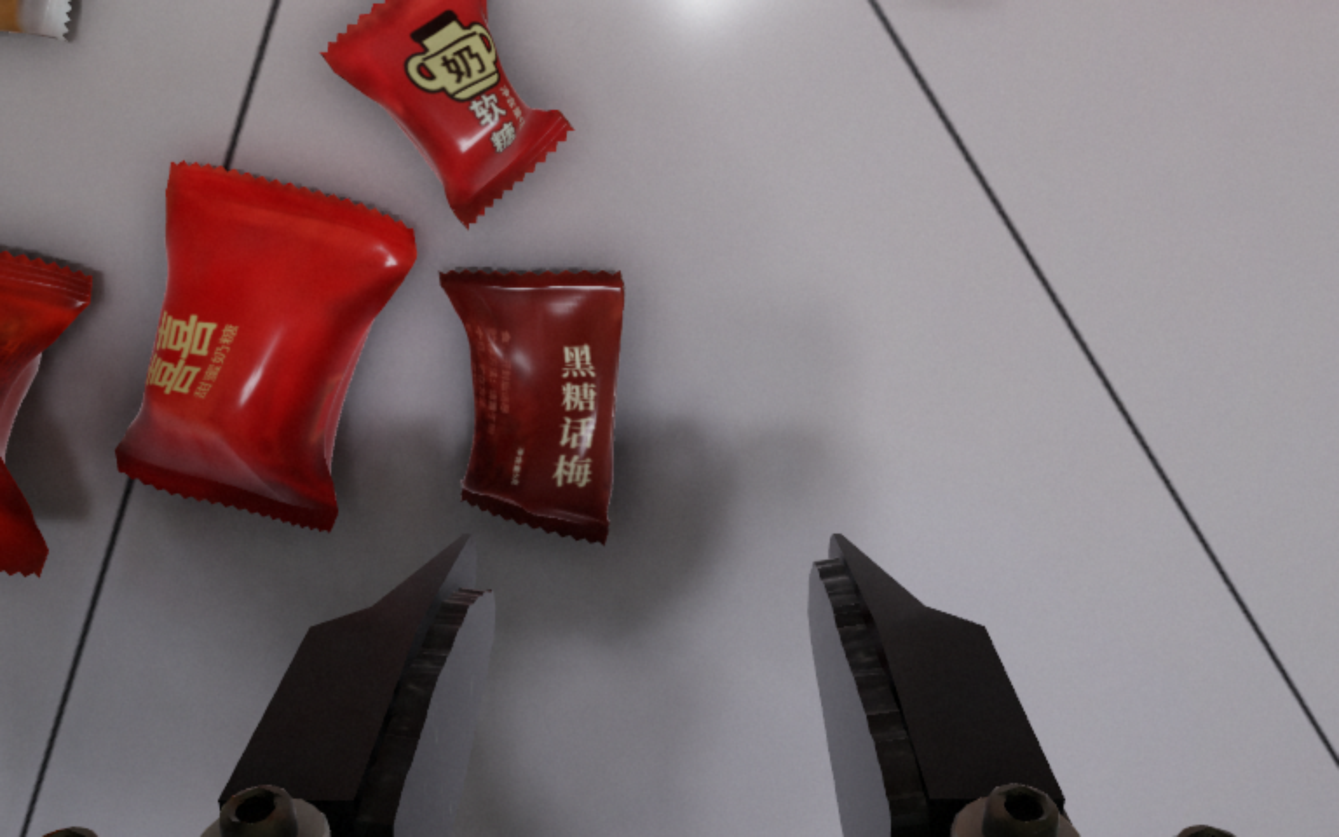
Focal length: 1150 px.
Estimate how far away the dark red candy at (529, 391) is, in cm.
21.9
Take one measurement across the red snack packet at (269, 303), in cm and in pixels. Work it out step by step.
True span: about 6.2 cm
Endpoints: (219, 501), (299, 188)
Span in pixels = sqrt((299 - 219)^2 + (501 - 188)^2) = 323 px
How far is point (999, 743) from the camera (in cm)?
10.0
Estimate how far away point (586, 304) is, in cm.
21.0
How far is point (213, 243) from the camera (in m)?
0.202
